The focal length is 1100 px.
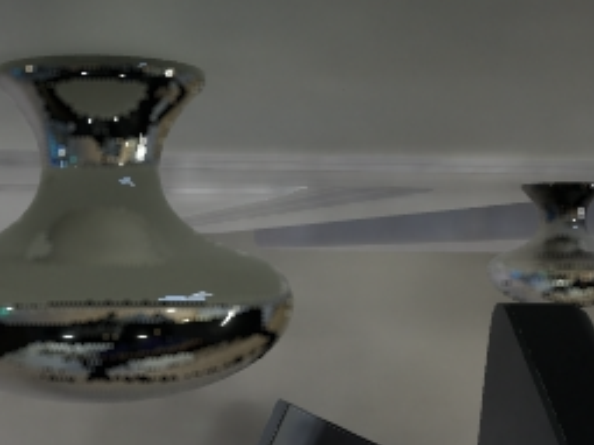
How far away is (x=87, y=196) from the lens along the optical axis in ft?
0.273

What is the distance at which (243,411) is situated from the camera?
88.8 cm

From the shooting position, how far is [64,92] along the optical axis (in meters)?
0.082

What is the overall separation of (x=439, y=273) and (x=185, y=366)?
2.845 feet

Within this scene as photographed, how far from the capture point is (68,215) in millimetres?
82

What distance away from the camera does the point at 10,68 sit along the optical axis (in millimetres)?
83

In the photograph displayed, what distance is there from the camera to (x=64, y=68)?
0.264ft

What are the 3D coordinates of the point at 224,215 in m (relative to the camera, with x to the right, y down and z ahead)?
(-0.032, -0.003, 0.485)

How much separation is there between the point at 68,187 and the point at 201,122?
0.040 meters

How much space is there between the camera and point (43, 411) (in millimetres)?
848

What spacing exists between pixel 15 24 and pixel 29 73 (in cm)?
1.2

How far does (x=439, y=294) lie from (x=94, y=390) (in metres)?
0.868

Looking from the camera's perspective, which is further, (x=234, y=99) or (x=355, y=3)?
(x=234, y=99)

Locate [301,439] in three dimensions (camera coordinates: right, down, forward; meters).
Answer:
(0.003, 0.160, 0.816)

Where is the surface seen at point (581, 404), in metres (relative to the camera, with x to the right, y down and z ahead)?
(0.018, 0.012, 0.073)

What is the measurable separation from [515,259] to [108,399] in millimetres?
159

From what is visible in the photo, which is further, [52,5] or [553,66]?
[553,66]

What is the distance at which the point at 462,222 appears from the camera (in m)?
0.425

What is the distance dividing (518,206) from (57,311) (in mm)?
320

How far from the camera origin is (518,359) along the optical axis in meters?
0.079
